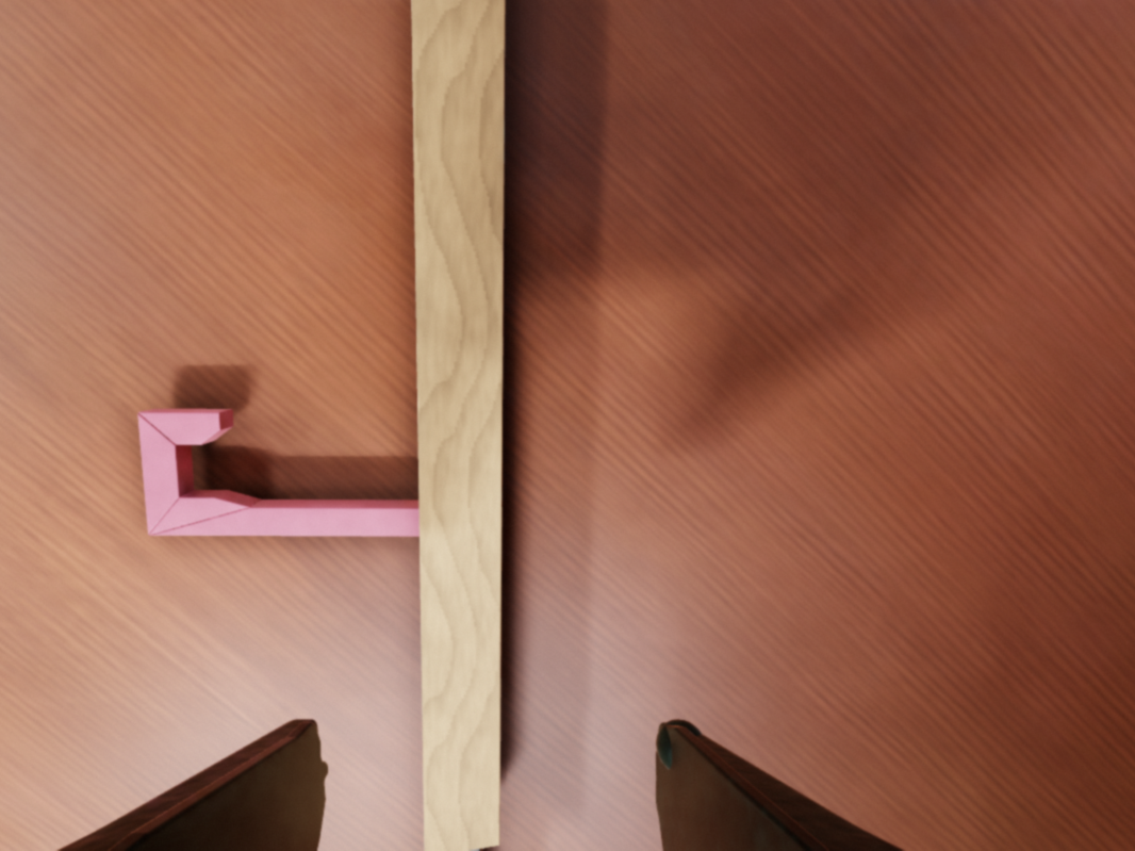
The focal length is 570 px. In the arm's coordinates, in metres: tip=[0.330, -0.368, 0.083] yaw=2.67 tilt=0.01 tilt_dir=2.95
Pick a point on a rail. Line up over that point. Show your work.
Rail: at (458, 464)
Where the gripper would land: (491, 638)
Error right in the image ≈ -0.006 m
Error up in the image ≈ 0.035 m
Image right, in the arm's axes = (cos(yaw), sin(yaw)) = (cos(2.67), sin(2.67)) = (-0.891, 0.454)
Image up, in the arm's axes = (-sin(yaw), cos(yaw)) = (-0.454, -0.891)
Move = error right × image right + error up × image up = -0.006 × (-0.891, 0.454) + 0.035 × (-0.454, -0.891) = (-0.011, -0.034) m
New position = tip + move = (0.330, -0.368) + (-0.011, -0.034) = (0.319, -0.402) m
Distance to move = √((-0.011)² + (-0.034)²) = 0.036 m
Lined up before the move (within 0.02 m)? 0.036 ≥ 0.02, so no
